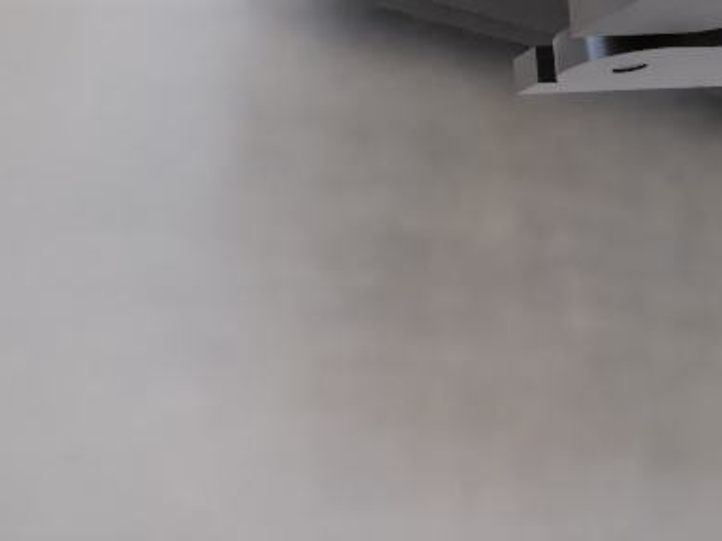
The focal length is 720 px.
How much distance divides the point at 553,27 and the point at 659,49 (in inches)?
4.76

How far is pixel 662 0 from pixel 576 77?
1.7 centimetres

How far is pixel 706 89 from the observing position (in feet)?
0.658

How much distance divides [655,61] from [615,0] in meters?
0.014

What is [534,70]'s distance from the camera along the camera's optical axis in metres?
0.066

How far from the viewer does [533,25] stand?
170 mm

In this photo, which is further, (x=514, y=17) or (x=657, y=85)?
(x=514, y=17)

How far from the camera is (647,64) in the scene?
2.47 inches

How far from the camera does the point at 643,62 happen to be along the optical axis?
0.062 m

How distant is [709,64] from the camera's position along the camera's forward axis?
6.5cm

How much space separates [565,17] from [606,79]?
0.108 m

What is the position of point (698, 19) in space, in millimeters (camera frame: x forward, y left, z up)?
(53, -25, 19)

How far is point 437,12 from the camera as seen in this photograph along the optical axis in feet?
0.591

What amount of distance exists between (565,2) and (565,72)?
0.109 metres

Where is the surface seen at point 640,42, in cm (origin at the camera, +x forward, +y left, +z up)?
(5.7, -2.2, 1.8)

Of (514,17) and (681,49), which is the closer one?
(681,49)

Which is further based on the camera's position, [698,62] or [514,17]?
[514,17]

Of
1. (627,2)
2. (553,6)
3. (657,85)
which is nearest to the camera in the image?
(627,2)

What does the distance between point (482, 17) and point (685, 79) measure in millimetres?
117

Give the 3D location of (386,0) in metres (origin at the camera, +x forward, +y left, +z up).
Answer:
(0.178, -0.007, 0.067)

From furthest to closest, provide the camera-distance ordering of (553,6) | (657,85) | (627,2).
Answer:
(553,6) > (657,85) > (627,2)

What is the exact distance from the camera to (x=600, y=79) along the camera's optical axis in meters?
0.067

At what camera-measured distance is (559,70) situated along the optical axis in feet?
0.207
